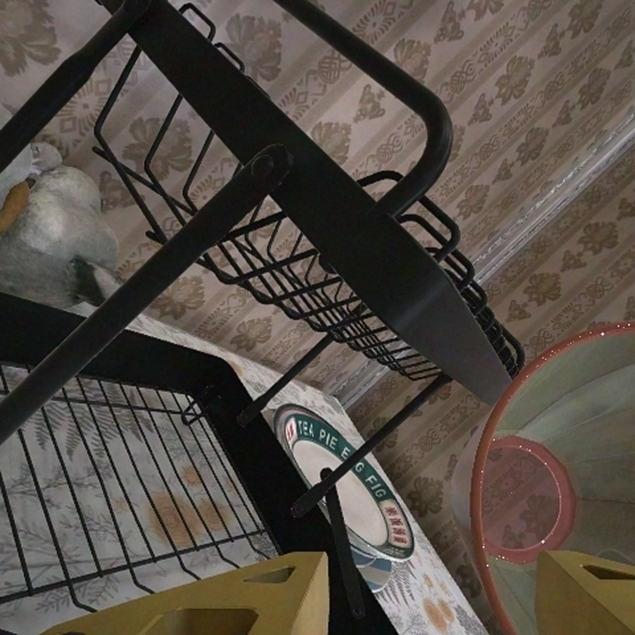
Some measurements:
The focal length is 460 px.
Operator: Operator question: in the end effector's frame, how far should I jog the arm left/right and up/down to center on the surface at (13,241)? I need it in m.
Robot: 0.282 meters to the left and 0.046 meters up
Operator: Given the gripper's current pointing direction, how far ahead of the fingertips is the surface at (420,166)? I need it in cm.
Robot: 4.3 centimeters
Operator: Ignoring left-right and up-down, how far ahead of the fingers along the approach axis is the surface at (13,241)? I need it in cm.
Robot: 28.2 centimeters
